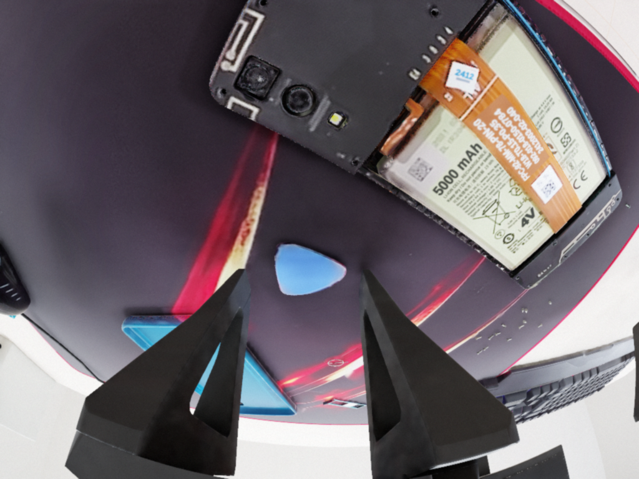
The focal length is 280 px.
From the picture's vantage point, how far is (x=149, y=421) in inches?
1.52

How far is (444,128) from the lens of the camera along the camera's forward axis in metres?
0.069

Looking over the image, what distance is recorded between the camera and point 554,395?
236mm

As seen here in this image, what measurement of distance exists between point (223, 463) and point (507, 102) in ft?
0.461

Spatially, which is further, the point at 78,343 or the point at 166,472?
the point at 78,343

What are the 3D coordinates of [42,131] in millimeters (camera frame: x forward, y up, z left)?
(70, 44, 113)

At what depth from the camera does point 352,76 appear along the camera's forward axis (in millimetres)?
61

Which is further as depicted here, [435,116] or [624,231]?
[624,231]

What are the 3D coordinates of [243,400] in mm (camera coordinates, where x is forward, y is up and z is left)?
(231, -151, 72)

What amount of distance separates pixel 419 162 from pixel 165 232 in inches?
3.86

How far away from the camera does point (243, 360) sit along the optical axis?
3.93 inches

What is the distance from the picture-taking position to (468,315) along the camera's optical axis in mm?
143

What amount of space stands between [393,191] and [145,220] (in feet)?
0.312

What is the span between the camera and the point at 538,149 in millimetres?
69

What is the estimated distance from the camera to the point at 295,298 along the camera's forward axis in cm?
13.0

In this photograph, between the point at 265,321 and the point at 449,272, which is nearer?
the point at 449,272

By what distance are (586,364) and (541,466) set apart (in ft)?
1.153
